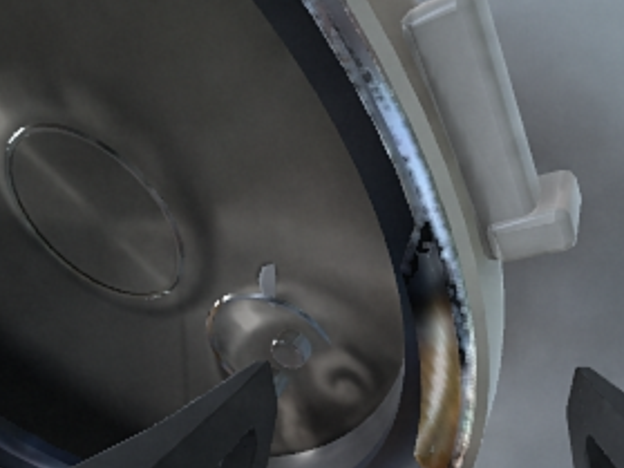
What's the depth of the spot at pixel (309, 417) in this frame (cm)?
18.5
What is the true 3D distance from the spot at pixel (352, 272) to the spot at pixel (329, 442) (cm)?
7.7
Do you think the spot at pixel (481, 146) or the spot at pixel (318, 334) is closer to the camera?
spot at pixel (481, 146)
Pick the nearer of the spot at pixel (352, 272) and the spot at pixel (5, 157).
spot at pixel (352, 272)
